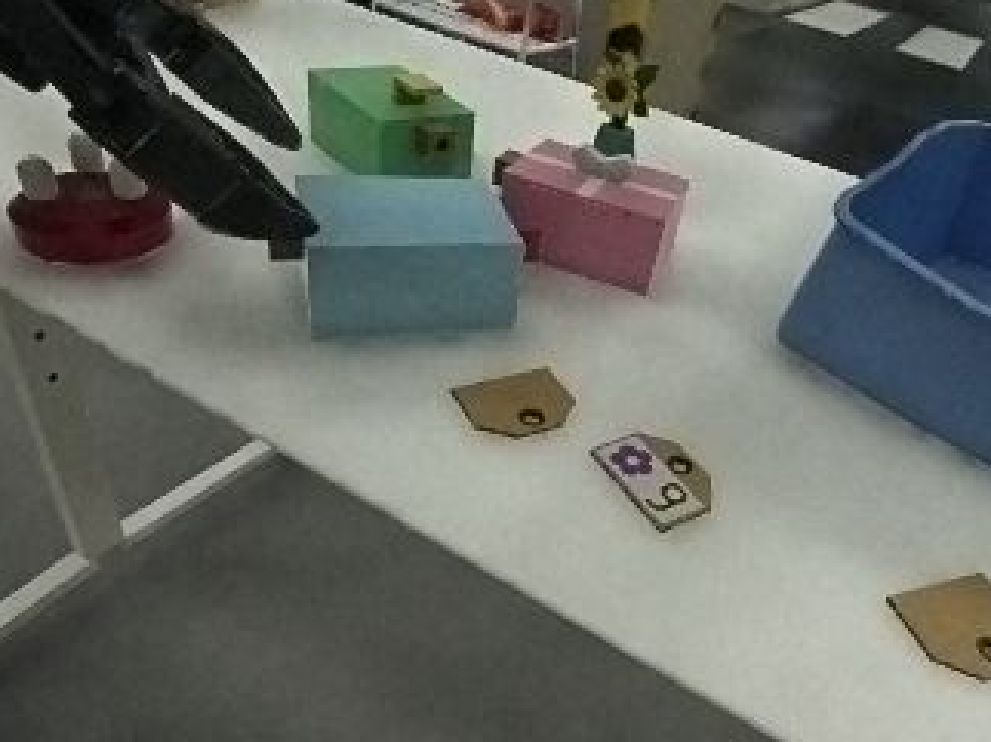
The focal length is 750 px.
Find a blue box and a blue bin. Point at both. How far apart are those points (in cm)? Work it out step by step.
Blue box: at (441, 250), depth ≈ 37.1 cm
Blue bin: at (980, 226), depth ≈ 57.6 cm
Gap across the image ≈ 37.1 cm
Depth gap = 57.6 − 37.1 = 20.5 cm
Straight-line distance = √(gap across the image² + depth gap²) = √(37.1² + 20.5²) = 42.4 cm
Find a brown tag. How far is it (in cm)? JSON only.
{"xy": [943, 614], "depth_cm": 30.5}
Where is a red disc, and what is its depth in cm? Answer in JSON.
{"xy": [53, 232], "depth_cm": 37.5}
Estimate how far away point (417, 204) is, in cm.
39.8
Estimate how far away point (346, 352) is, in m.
0.376
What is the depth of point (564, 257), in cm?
47.5
